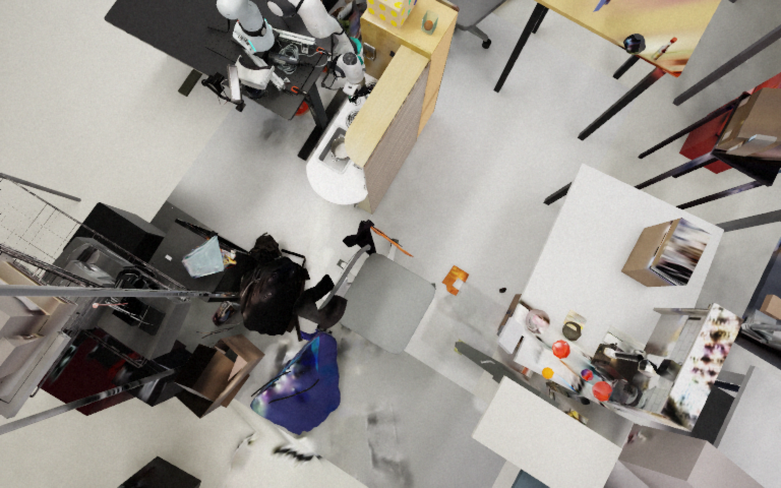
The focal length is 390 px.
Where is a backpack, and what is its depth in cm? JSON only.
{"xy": [276, 277], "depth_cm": 225.7}
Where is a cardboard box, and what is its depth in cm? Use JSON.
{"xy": [659, 248], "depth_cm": 189.0}
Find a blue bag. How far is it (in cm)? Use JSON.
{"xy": [302, 401], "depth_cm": 246.0}
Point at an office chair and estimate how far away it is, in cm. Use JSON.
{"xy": [403, 300], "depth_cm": 219.9}
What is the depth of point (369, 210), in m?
2.651
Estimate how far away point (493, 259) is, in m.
2.700
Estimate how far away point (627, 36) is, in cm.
193.0
